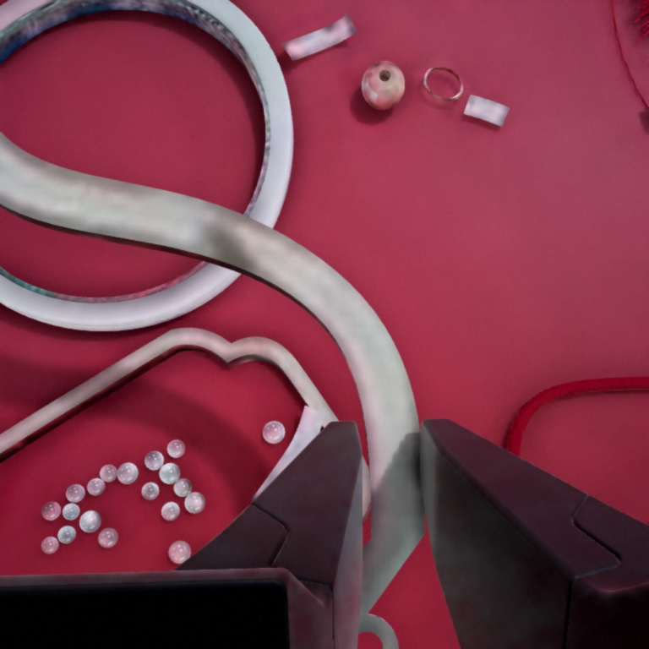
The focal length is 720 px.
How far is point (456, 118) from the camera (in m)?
0.176
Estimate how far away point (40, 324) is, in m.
0.165
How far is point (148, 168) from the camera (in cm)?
17.3
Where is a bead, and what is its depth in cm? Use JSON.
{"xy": [389, 84], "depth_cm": 16.8}
